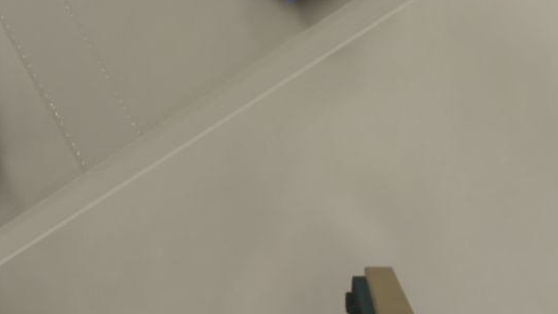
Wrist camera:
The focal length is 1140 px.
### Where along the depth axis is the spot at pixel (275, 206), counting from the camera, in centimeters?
26.8 cm

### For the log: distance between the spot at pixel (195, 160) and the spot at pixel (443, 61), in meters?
0.063 m

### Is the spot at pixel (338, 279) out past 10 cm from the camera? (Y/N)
Y

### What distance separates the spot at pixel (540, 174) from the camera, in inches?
10.1 in

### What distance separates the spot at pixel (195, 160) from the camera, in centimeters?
27.3 cm

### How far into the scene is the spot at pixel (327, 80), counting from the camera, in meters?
0.268 m

